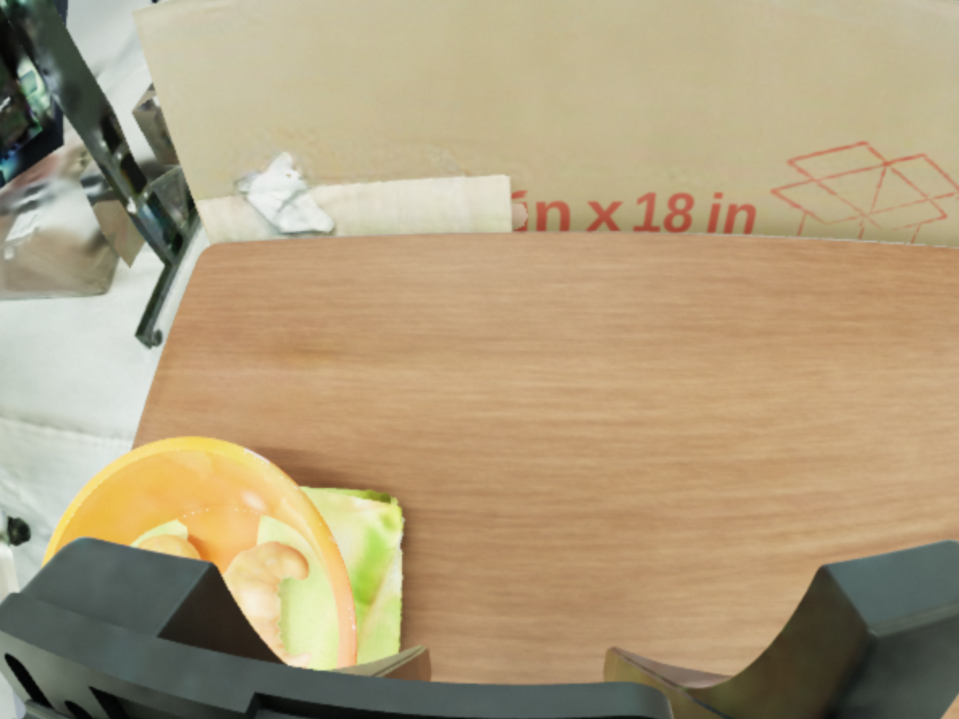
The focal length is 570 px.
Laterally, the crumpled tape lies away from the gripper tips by 14 cm left.
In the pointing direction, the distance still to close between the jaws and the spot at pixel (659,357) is 17 cm.
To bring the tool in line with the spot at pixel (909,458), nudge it right.
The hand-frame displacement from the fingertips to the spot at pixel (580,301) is 3 cm right, 5 cm up and 20 cm forward.
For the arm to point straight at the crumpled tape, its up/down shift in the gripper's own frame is 9 cm up.
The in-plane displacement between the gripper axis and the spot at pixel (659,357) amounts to 7 cm right and 3 cm up.
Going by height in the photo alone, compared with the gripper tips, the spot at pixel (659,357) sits higher.
